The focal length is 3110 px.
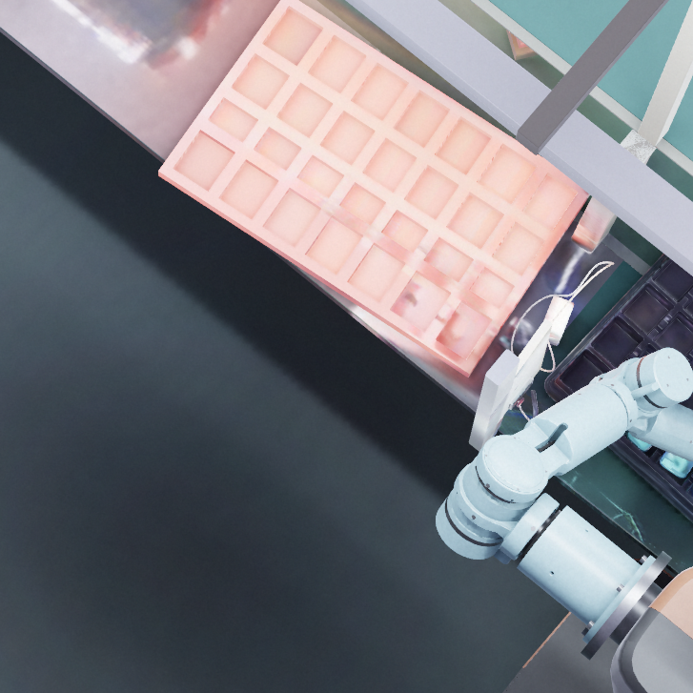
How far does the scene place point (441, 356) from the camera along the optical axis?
4.46 m

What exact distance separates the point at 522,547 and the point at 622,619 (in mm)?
161

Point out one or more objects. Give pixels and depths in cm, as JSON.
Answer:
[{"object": "pink crate", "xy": [296, 178], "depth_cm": 450.5}]

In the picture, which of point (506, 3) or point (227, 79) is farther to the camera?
point (227, 79)

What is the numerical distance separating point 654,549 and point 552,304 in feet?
1.24

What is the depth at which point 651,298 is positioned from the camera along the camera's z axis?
14.692ft

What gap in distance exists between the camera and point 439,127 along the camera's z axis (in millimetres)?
4531

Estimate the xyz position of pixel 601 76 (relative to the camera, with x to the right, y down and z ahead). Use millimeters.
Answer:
(258, -272, 3122)

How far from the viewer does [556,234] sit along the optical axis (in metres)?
4.50

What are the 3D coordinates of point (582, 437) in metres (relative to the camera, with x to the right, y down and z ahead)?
(0.302, 0.116, 3.972)

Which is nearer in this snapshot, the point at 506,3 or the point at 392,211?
the point at 506,3

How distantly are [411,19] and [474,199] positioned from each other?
1.38 metres

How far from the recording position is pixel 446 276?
4478 millimetres

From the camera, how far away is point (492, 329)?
446.2 centimetres

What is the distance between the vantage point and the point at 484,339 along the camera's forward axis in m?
4.46

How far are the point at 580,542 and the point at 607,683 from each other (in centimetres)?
97.1

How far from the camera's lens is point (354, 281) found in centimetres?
448.2
